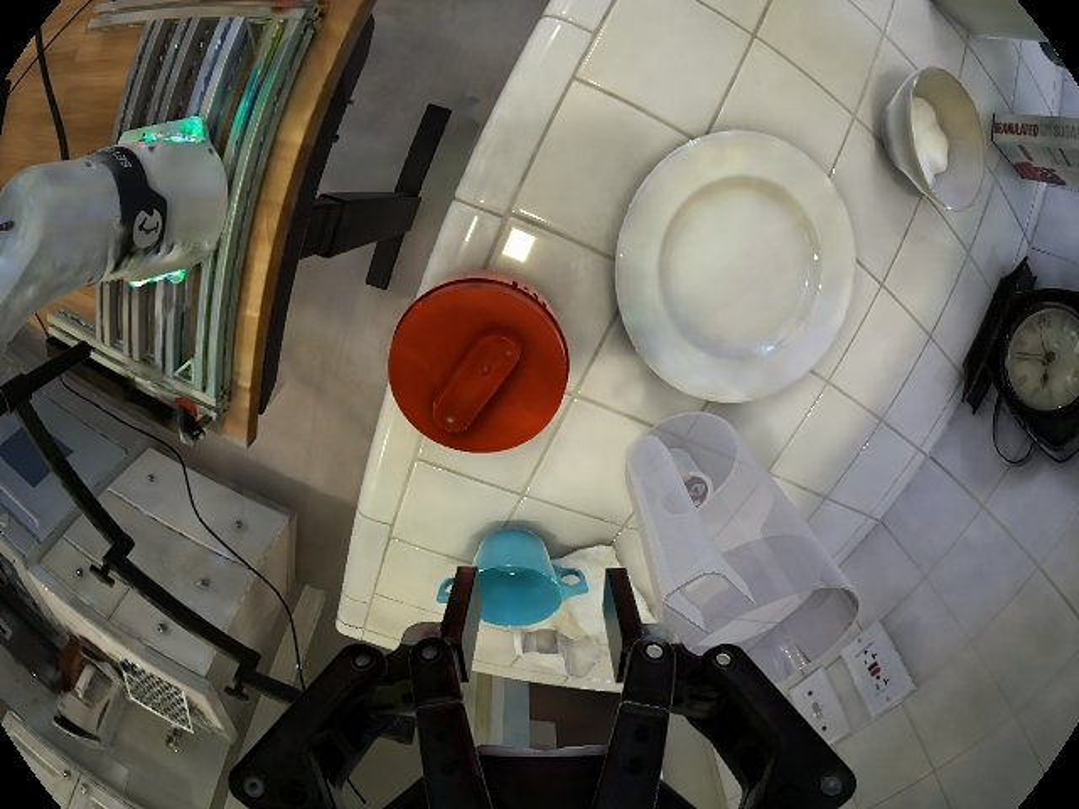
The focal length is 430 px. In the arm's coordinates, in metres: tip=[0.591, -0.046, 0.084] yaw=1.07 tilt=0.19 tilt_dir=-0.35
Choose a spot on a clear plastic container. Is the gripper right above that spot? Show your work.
Clear plastic container: pixel (796, 604)
Where the gripper would land: (534, 400)
Gap right in the image ≈ 0.197 m
Gap up in the image ≈ -0.126 m
Image right, in the arm's axes = (cos(yaw), sin(yaw)) = (cos(1.07), sin(1.07)) = (0.480, 0.877)
Image up, in the arm's axes = (-sin(yaw), cos(yaw)) = (-0.877, 0.480)
Move = gap right × image right + gap up × image up = 0.197 × (0.480, 0.877) + (-0.126) × (-0.877, 0.480) = (0.205, 0.112) m
Goal = tip + move = (0.591, -0.046) + (0.205, 0.112) = (0.796, 0.066) m
Length of the move = √(0.205² + 0.112²) = 0.234 m
Lined up (within 0.02 m)? 0.234 ≥ 0.02, so no
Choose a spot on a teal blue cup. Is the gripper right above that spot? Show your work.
Teal blue cup: pixel (506, 597)
Where the gripper would land: (534, 400)
Gap right in the image ≈ -0.029 m
Gap up in the image ≈ -0.242 m
Image right, in the arm's axes = (cos(yaw), sin(yaw)) = (cos(1.07), sin(1.07)) = (0.480, 0.877)
Image up, in the arm's axes = (-sin(yaw), cos(yaw)) = (-0.877, 0.480)
Move = gap right × image right + gap up × image up = -0.029 × (0.480, 0.877) + (-0.242) × (-0.877, 0.480) = (0.198, -0.142) m
Goal = tip + move = (0.591, -0.046) + (0.198, -0.142) = (0.789, -0.188) m
Length of the move = √(0.198² + (-0.142)²) = 0.244 m
Lined up (within 0.02 m)? 0.244 ≥ 0.02, so no
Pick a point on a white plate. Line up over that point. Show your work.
White plate: pixel (759, 263)
Where the gripper would land: (534, 400)
Gap right in the image ≈ 0.175 m
Gap up in the image ≈ 0.092 m
Image right, in the arm's axes = (cos(yaw), sin(yaw)) = (cos(1.07), sin(1.07)) = (0.480, 0.877)
Image up, in the arm's axes = (-sin(yaw), cos(yaw)) = (-0.877, 0.480)
Move = gap right × image right + gap up × image up = 0.175 × (0.480, 0.877) + 0.092 × (-0.877, 0.480) = (0.003, 0.198) m
Goal = tip + move = (0.591, -0.046) + (0.003, 0.198) = (0.594, 0.152) m
Length of the move = √(0.003² + 0.198²) = 0.198 m
Lined up before the move (within 0.02 m)? 0.198 ≥ 0.02, so no
